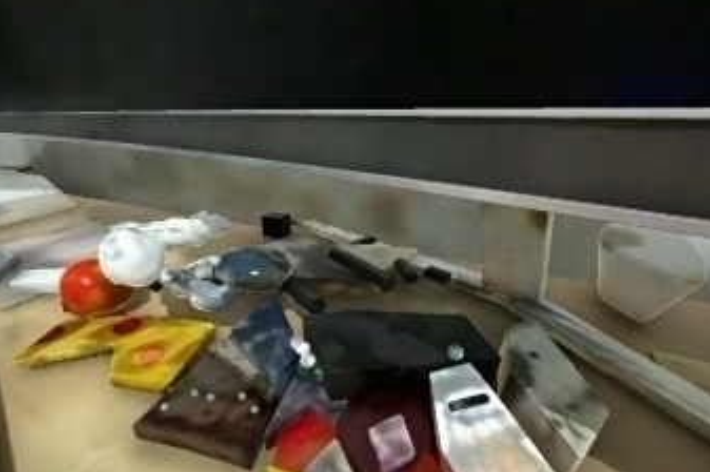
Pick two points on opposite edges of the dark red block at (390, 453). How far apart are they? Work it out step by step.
Real span ≈ 2.6 cm
Edge pixels: (345, 457), (427, 450)
Apparent span = √((427 − 345)² + (457 − 450)²) = 82 px
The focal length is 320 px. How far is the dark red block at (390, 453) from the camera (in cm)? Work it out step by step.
Depth = focal length × real span ÷ apparent span = 320 × 2.6 ÷ 82 = 10.1 cm
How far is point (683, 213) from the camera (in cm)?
4.5
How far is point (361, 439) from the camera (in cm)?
10.3
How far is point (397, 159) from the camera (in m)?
0.07
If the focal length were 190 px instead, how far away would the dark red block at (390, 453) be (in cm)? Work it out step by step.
Depth = focal length × real span ÷ apparent span = 190 × 2.6 ÷ 82 = 6.0 cm
